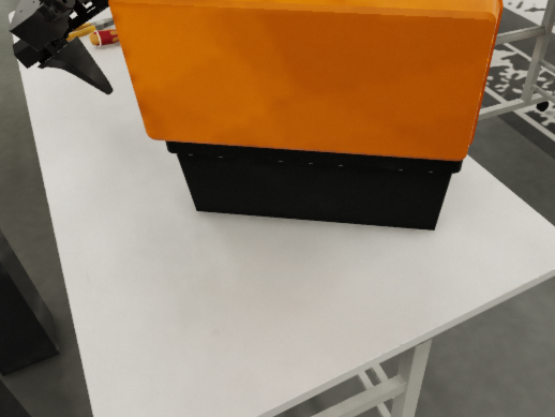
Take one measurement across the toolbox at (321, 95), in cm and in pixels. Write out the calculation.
Real span: about 34.6 cm
Edges: (130, 80), (479, 108)
Apparent span = sqrt((479 - 130)^2 + (108 - 80)^2) = 350 px
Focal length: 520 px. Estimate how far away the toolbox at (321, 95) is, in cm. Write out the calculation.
Distance = focal length * real span / apparent span = 520 * 34.6 / 350 = 51.4 cm
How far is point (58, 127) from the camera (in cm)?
88.6
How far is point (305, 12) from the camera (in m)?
0.46
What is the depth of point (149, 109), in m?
0.55
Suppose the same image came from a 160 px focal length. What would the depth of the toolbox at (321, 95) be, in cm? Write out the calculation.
Distance = focal length * real span / apparent span = 160 * 34.6 / 350 = 15.8 cm
